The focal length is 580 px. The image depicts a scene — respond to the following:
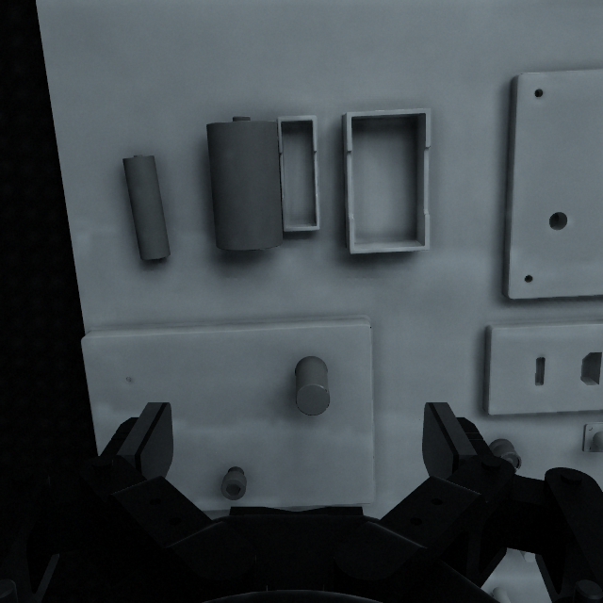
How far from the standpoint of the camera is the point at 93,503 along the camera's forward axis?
141mm

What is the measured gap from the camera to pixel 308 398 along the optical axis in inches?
10.52

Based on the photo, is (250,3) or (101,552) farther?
(250,3)

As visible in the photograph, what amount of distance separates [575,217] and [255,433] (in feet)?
0.652

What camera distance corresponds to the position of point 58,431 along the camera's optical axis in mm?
333

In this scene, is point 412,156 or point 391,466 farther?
point 391,466

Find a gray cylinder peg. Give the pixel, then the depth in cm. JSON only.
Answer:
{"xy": [313, 374], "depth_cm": 27.7}

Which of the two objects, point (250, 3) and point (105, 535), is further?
point (250, 3)

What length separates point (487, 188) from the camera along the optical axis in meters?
0.292

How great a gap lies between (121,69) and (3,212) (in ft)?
0.321

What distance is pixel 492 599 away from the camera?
0.108 m

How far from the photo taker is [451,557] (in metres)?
0.132

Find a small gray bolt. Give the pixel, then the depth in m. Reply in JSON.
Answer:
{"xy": [233, 486], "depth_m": 0.308}

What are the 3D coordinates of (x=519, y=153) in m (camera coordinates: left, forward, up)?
(-0.106, 0.280, 0.072)

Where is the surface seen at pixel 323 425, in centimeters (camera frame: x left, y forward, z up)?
(-1.2, 31.0, -6.7)

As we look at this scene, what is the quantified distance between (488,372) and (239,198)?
0.531 feet

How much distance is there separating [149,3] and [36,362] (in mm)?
197

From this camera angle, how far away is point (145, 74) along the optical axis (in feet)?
0.912

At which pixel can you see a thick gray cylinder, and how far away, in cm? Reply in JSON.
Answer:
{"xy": [241, 212], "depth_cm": 26.2}

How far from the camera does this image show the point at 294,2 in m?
0.270

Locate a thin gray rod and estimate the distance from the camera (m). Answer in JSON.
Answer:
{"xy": [149, 201], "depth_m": 0.279}
